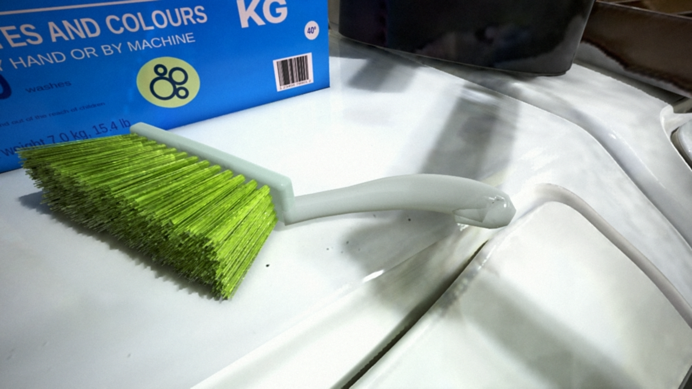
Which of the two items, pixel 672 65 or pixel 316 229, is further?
pixel 672 65

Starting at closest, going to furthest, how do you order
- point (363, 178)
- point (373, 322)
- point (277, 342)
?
point (277, 342) → point (373, 322) → point (363, 178)

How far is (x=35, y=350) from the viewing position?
0.12m

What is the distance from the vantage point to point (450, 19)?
0.34 metres

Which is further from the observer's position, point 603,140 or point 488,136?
point 603,140

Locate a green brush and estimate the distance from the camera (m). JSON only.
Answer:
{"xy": [199, 189], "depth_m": 0.148}

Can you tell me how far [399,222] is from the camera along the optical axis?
177 mm

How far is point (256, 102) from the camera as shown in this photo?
286mm

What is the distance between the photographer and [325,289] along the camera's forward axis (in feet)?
0.48

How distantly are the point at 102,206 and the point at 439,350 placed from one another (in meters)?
0.17

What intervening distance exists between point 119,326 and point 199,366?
39 millimetres

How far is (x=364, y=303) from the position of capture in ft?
0.50

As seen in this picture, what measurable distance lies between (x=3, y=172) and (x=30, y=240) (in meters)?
0.09

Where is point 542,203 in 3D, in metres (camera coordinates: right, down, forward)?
(0.140, 0.006, 0.220)

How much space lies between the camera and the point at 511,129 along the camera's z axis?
0.847ft

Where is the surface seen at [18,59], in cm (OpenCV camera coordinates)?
(-19.7, -8.1, 18.5)

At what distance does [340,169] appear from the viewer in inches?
8.36

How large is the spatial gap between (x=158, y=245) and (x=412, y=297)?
0.13 meters
